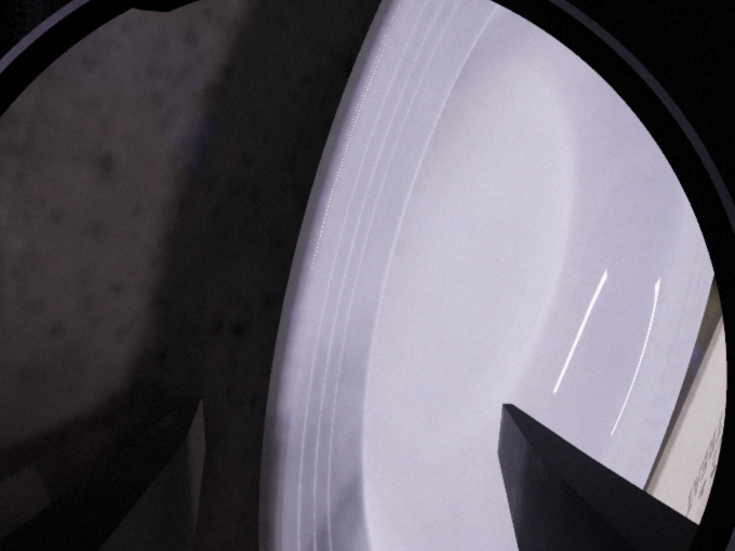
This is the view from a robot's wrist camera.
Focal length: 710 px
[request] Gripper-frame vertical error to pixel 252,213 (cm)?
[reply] 2.9 cm up.
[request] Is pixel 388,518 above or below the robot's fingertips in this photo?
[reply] Below.
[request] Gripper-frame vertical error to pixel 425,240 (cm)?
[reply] 1.3 cm up.
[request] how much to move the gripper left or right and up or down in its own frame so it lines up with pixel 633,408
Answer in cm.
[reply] 9.9 cm right, 6.7 cm down.
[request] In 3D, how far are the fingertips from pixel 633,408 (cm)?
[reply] Roughly 16.1 cm.
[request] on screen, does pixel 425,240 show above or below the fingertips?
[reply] Above.
